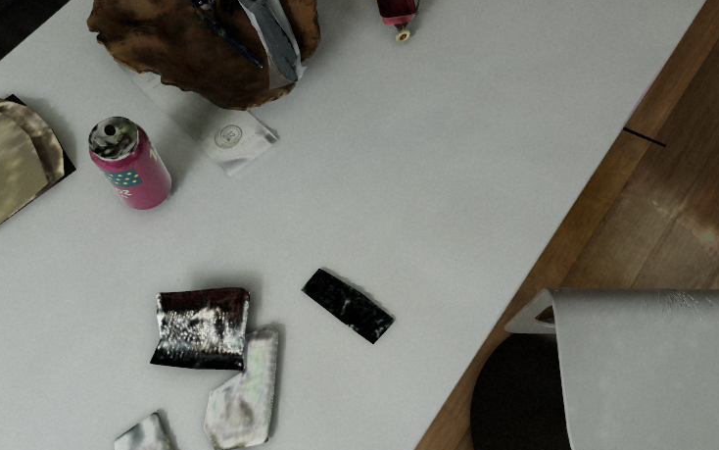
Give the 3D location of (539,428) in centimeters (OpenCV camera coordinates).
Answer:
(37.5, 42.5, 139.4)

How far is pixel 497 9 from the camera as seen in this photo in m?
0.964

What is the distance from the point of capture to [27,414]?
2.414ft

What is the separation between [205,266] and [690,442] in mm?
681

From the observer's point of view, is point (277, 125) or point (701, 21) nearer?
point (277, 125)

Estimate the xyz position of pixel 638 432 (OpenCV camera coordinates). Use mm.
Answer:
(378, 281, 903)

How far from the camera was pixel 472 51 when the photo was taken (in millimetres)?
934

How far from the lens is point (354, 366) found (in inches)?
29.60

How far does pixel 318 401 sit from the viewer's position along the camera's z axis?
736 mm

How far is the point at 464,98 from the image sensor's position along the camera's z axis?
0.901m

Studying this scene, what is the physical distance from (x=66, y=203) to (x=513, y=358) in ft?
3.276

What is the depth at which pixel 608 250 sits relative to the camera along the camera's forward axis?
1592mm

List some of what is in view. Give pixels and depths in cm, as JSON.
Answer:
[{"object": "black strip", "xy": [342, 304], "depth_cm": 77.9}, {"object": "dark small packet", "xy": [206, 328], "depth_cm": 74.7}, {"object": "long grey plastic packaging", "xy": [269, 34], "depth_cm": 88.4}, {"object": "pink soda can", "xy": [141, 172], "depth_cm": 76.1}, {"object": "blue pen", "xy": [221, 31], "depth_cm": 92.5}, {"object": "red toy wagon", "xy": [396, 11], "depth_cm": 93.5}]

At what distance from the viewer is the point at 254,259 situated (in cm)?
80.8

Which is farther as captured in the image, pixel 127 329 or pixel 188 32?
pixel 188 32

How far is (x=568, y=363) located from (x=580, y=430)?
0.093 m

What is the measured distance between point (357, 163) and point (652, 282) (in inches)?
39.47

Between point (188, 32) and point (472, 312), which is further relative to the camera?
point (188, 32)
